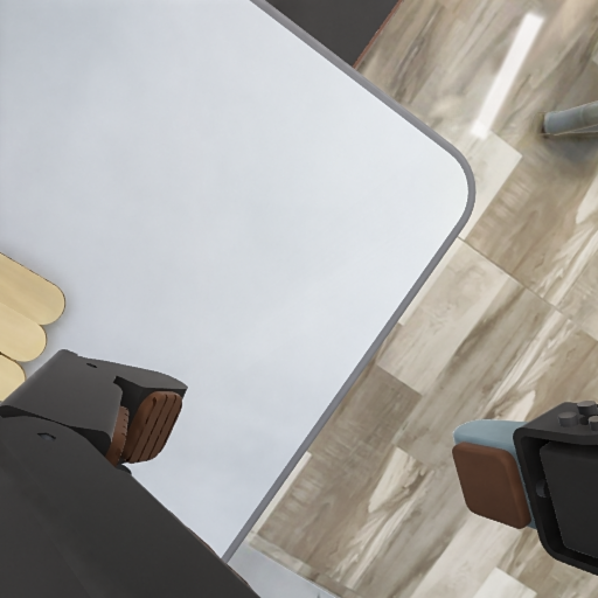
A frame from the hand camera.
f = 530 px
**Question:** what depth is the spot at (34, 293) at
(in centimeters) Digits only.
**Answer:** 20.8

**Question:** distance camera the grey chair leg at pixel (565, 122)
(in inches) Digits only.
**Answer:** 31.6

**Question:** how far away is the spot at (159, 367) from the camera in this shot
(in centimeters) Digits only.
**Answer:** 21.9

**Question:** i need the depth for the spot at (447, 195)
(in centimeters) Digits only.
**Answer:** 22.3

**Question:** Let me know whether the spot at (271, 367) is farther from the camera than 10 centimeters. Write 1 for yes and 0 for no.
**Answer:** 1

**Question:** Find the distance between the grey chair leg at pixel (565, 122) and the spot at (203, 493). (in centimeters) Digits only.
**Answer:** 80.9

